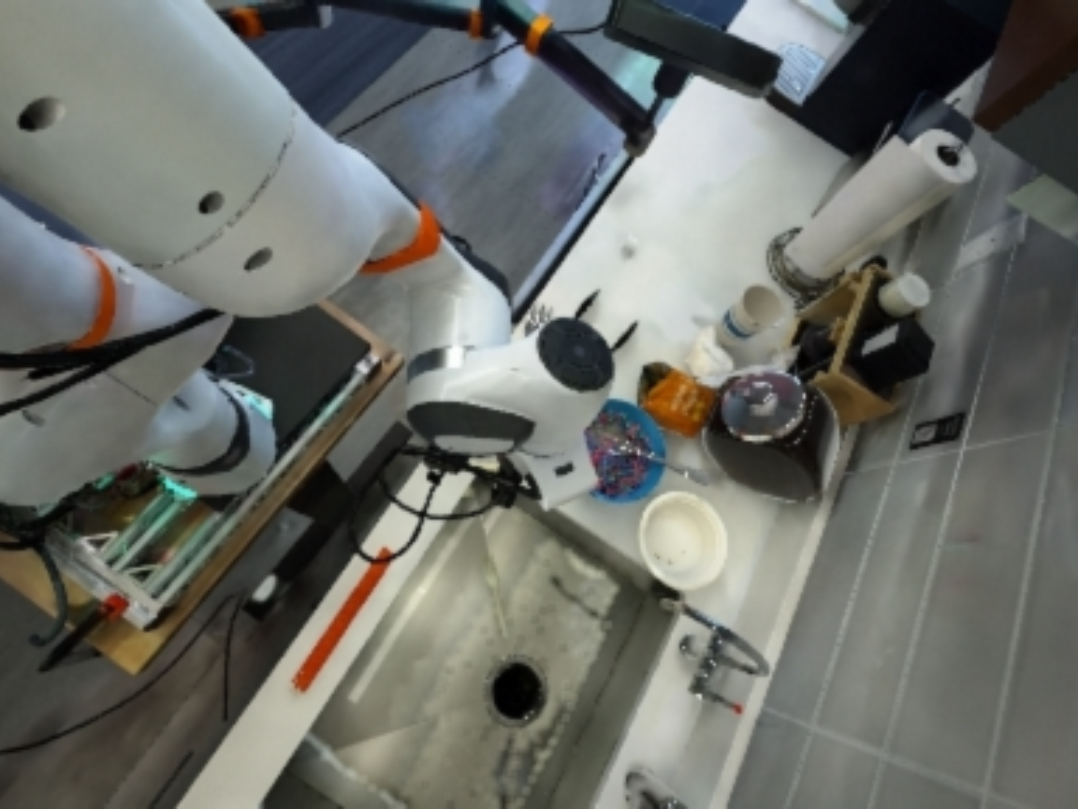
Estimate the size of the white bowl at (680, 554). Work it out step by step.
Real span ~ 15.3 cm
Edges: (683, 492), (683, 589)
Span in pixels = 589 - 492 = 97 px
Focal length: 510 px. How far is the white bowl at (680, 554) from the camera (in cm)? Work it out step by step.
Distance = focal length * real span / span in pixels = 510 * 15.3 / 97 = 80.4 cm
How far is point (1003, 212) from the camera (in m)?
0.898
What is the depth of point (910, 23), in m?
1.007
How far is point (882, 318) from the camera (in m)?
0.867
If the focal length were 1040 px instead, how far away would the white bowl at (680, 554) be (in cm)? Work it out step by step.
Distance = focal length * real span / span in pixels = 1040 * 15.3 / 97 = 164.0 cm
